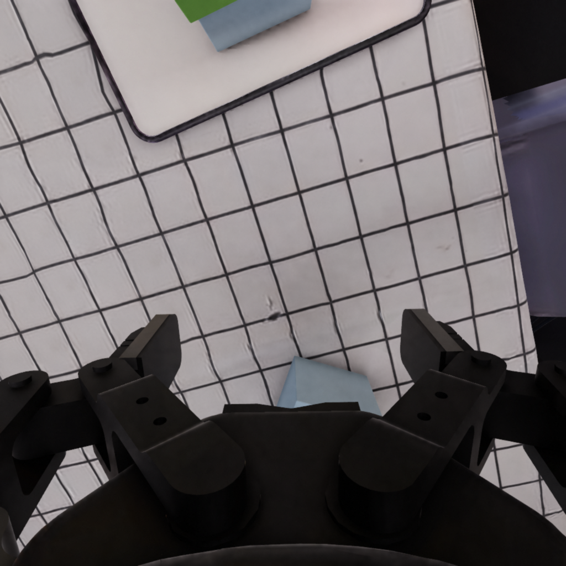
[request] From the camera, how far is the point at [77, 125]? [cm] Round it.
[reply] 29 cm
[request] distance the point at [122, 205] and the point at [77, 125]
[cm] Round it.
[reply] 7 cm
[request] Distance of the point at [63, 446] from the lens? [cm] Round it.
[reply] 10 cm
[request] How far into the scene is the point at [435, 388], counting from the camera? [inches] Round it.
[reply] 3 in
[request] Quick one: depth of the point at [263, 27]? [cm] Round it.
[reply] 26 cm
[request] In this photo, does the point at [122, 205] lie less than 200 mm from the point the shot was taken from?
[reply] no
